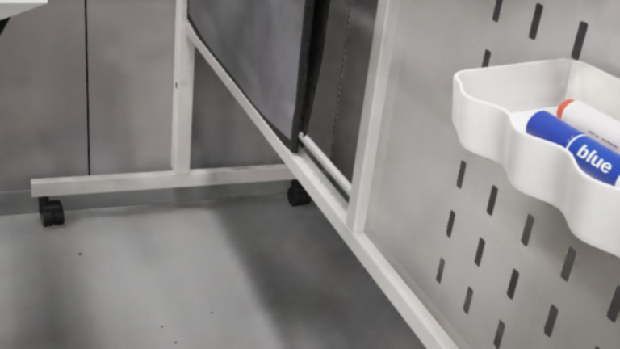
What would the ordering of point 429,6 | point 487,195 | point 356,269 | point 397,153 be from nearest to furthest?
point 487,195 → point 429,6 → point 397,153 → point 356,269

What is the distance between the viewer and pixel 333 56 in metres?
1.482

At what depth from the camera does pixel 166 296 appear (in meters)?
1.211

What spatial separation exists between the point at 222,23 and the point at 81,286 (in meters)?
0.493

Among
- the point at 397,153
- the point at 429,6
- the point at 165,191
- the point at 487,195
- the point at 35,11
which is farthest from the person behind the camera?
the point at 165,191

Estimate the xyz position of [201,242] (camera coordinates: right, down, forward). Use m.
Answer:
(-0.201, 0.126, 1.373)

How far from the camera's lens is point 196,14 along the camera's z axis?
120.4 centimetres

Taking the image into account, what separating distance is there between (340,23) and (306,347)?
0.650m

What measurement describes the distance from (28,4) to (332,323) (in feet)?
3.613

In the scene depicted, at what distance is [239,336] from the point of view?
1140 mm

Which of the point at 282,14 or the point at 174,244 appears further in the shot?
the point at 174,244

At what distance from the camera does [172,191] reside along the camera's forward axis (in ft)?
4.880

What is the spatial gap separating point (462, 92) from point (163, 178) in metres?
1.094

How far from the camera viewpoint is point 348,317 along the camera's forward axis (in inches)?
47.86

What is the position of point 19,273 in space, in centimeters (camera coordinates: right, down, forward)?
(-47.9, 16.3, 122.5)

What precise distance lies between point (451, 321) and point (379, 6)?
256 millimetres

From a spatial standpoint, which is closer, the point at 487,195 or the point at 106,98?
the point at 487,195

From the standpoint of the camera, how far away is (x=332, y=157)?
5.189ft

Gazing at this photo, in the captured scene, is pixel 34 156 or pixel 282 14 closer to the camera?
pixel 282 14

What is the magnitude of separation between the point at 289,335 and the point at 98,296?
0.316 meters

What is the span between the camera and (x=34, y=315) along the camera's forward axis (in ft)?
3.714

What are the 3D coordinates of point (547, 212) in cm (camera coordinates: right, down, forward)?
(14.3, 2.3, 44.5)

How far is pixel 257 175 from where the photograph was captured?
1469mm
